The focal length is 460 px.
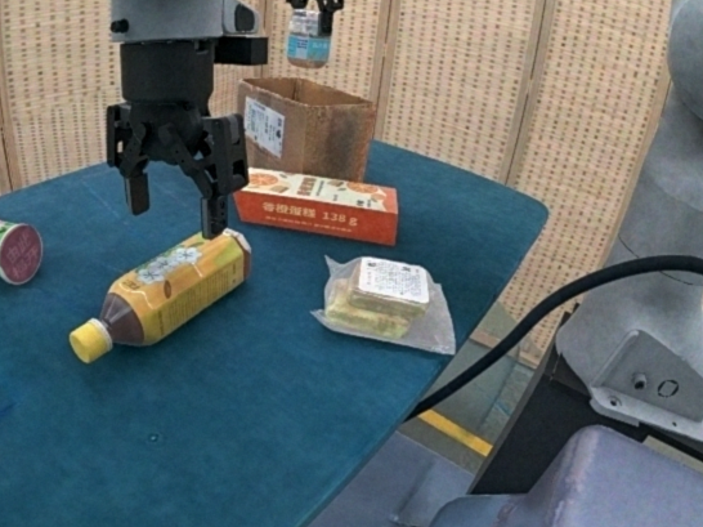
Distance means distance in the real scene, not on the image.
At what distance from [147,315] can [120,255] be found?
191 mm

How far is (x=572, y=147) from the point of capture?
119.5cm

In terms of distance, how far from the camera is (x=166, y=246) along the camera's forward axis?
54.4 cm

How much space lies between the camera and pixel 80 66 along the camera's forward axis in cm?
106.7

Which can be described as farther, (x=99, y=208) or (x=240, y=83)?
(x=240, y=83)

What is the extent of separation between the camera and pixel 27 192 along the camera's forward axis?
0.63 metres

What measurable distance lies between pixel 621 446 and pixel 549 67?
1100 mm

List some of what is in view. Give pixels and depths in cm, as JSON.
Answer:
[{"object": "packaged food", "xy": [426, 322], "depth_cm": 43.5}, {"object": "tea bottle", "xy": [182, 295], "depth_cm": 39.4}, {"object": "clear jar", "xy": [314, 57], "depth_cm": 67.7}]

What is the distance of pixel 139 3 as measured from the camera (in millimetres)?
260

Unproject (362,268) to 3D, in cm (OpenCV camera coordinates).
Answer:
(1.1, 0.5, 46.8)

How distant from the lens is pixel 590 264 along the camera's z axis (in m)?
1.31

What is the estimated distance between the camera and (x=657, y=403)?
0.39 meters

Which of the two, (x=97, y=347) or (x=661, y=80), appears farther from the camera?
(x=661, y=80)

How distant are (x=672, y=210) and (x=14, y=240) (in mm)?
645

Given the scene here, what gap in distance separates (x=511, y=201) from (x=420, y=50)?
757 mm

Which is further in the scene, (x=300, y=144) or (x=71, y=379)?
(x=300, y=144)

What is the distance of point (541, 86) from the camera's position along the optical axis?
3.813 ft

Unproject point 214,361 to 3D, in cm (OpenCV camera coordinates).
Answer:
(-12.1, 8.7, 39.4)
